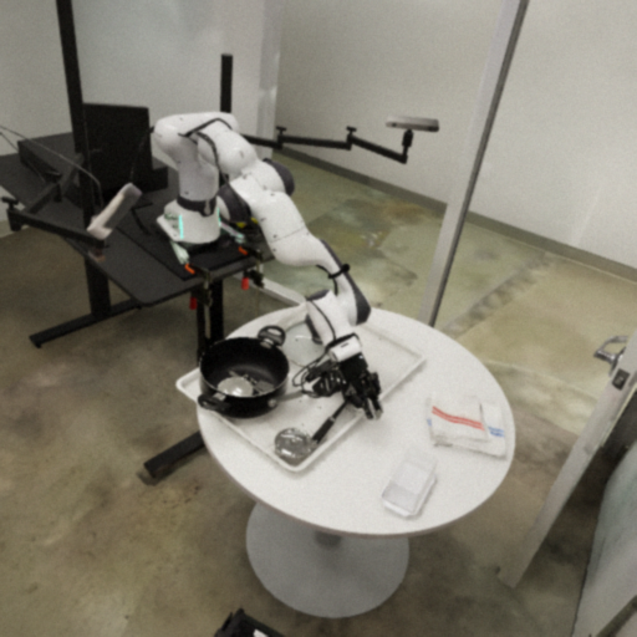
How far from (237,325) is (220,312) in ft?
3.383

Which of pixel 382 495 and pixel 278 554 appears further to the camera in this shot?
pixel 278 554

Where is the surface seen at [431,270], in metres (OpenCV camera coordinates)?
(0.509, -0.216, 2.725)

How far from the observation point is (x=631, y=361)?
4.893 ft

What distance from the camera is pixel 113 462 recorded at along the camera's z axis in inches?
91.26

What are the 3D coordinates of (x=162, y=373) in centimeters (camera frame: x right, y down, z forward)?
(-71.0, 25.2, 274.3)

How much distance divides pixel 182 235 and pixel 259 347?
465 mm

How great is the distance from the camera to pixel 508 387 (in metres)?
2.953

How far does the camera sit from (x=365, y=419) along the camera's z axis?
1667mm

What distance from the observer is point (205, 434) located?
156.1cm

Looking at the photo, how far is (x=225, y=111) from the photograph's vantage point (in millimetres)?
2040

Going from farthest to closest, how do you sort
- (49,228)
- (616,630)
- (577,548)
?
(577,548)
(616,630)
(49,228)

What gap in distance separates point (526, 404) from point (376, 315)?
1.197 m

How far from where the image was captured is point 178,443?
7.719ft

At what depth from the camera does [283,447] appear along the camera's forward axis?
1499mm

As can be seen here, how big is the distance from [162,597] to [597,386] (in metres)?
2.281

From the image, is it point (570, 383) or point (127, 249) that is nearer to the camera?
point (127, 249)
